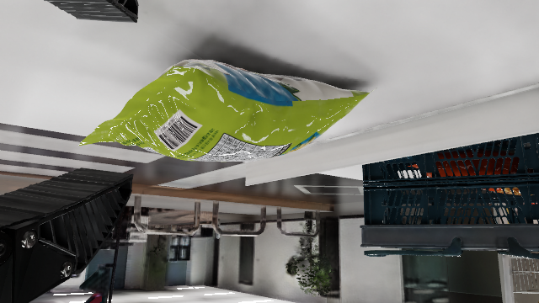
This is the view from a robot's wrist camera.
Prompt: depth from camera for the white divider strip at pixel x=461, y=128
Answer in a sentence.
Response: It's about 0.453 metres away.

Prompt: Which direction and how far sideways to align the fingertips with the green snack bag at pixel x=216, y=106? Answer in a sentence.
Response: It's 0.023 metres to the right.

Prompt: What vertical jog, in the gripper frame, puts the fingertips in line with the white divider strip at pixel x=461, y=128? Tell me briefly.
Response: 0.023 metres down.

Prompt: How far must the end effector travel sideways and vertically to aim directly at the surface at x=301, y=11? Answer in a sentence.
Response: 0.079 metres to the right and 0.061 metres up should do it.

